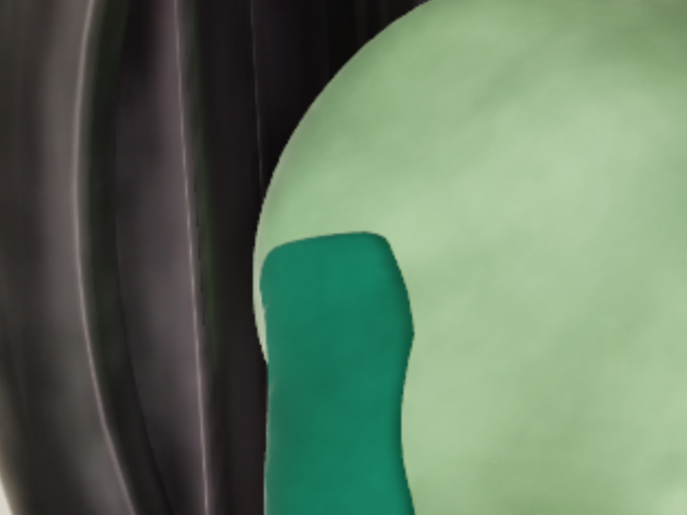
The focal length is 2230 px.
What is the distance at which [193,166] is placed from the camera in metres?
0.224

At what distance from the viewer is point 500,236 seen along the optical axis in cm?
18.9

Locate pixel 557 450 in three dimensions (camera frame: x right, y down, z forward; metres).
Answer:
(0.016, 0.015, 0.168)

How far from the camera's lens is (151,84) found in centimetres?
22.0

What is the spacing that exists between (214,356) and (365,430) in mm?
60

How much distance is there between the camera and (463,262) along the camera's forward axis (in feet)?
0.620

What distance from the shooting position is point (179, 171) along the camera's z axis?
8.79 inches

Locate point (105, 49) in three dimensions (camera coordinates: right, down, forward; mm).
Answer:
(-22, -20, 215)

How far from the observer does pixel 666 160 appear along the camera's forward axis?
184 mm

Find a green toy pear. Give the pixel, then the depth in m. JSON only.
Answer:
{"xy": [664, 448], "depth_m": 0.166}

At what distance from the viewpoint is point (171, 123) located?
0.726ft

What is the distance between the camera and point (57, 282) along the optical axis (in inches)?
8.74
